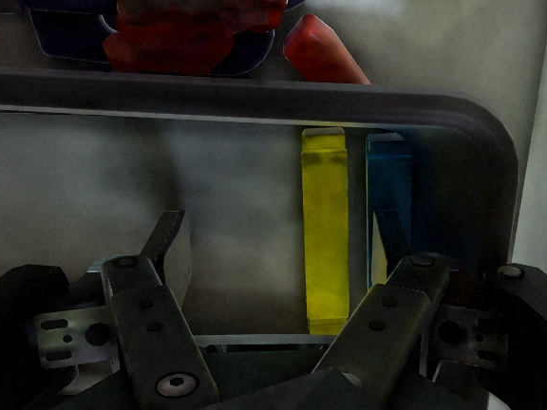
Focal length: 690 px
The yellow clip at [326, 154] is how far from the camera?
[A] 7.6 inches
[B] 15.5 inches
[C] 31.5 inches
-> A
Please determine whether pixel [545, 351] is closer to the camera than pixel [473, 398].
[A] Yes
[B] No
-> A
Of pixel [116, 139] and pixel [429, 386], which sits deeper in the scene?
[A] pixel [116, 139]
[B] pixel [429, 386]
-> A
